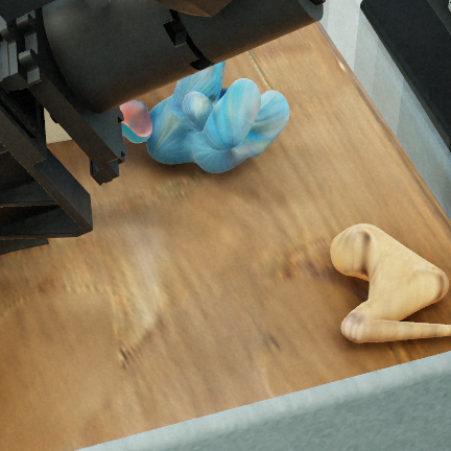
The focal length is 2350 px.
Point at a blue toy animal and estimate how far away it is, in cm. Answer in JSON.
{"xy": [250, 121], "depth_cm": 110.0}
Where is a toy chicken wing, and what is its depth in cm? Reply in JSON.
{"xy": [419, 284], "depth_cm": 104.8}
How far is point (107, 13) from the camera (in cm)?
96.6
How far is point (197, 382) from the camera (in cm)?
102.7
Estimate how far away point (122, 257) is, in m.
1.090
